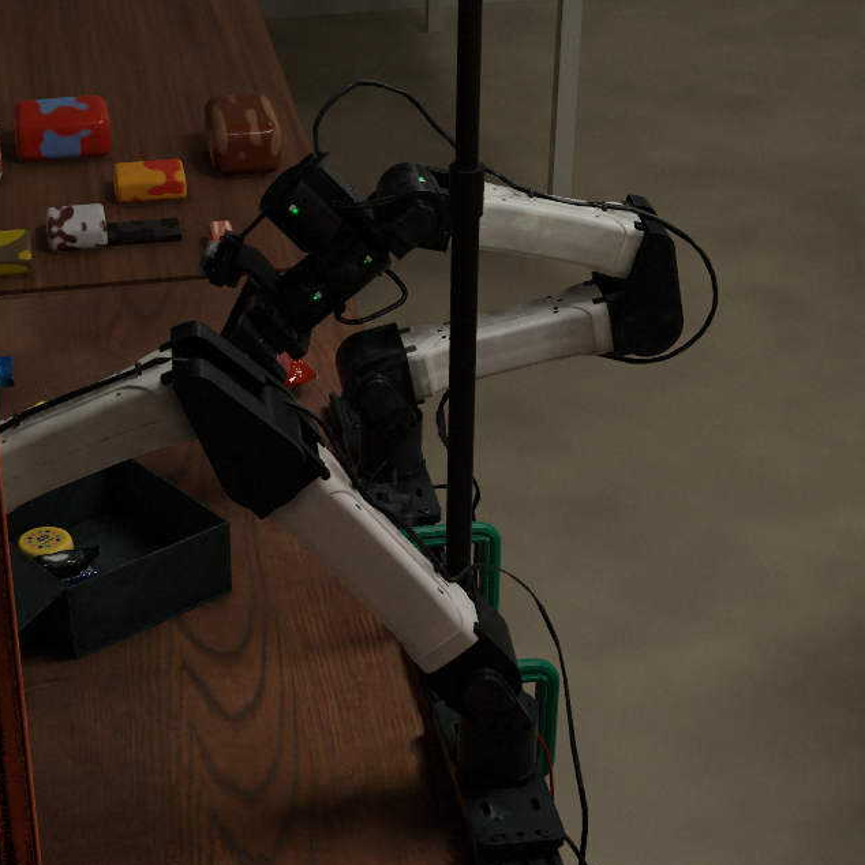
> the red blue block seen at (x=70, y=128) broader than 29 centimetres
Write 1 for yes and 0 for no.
0
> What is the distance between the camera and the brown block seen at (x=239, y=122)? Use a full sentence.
The estimated depth of the brown block seen at (x=239, y=122) from the camera is 289 centimetres.
